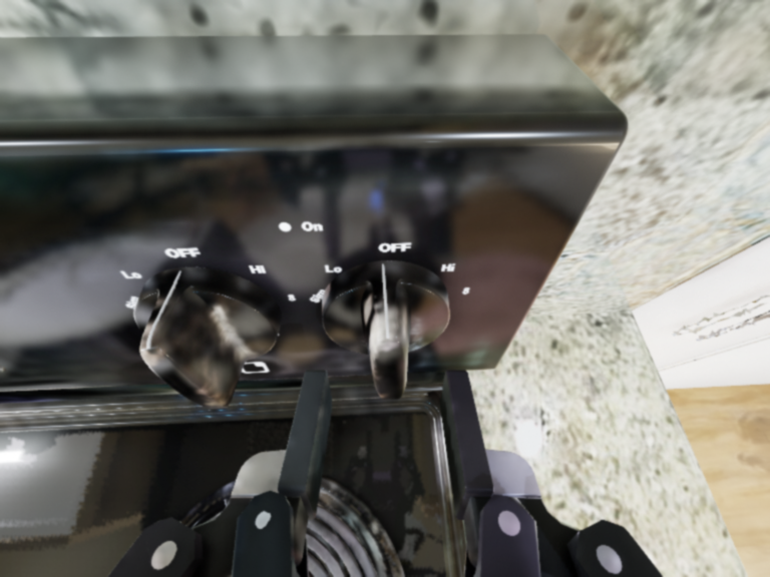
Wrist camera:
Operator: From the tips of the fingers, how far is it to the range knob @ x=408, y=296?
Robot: Approximately 33 millimetres.
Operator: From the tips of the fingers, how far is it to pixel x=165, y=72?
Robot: Approximately 125 millimetres.
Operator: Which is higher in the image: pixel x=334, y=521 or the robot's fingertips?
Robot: The robot's fingertips.
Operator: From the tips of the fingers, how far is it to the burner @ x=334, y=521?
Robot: Approximately 226 millimetres.
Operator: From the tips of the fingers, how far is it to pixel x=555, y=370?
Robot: Approximately 369 millimetres.
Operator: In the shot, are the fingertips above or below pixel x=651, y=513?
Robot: Above.
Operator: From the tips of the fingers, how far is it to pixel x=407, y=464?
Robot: Approximately 233 millimetres.
